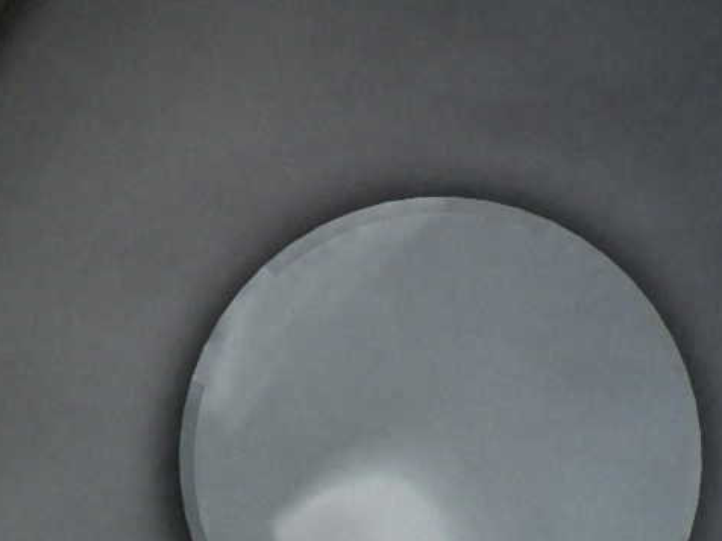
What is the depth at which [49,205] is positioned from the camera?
6.40 inches

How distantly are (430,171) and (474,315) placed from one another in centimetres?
2.4

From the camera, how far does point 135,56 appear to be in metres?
0.162

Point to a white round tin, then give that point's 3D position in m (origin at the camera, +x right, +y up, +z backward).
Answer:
[534,447], at (0.021, -0.021, -0.149)

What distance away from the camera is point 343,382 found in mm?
148

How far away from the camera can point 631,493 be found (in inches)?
5.88

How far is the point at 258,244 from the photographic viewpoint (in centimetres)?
16.3

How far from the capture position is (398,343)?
0.487ft

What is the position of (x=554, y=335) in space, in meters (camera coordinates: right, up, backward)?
(0.023, -0.008, -0.149)

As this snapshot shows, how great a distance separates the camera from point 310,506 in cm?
14.9

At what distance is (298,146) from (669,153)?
0.163 feet

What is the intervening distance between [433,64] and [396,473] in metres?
0.054

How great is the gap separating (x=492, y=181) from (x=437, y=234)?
19 mm

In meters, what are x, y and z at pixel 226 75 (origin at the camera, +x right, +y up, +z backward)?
(-0.018, 0.026, -0.163)

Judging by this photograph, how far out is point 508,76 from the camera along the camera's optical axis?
16.3cm
